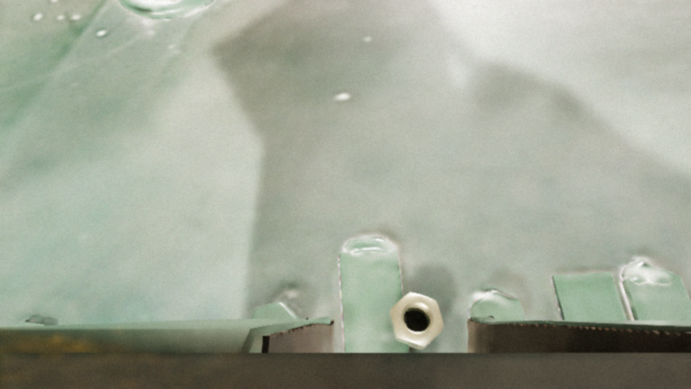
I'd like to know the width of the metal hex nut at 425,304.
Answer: approximately 1.7 cm
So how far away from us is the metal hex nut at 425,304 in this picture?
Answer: approximately 15.5 cm
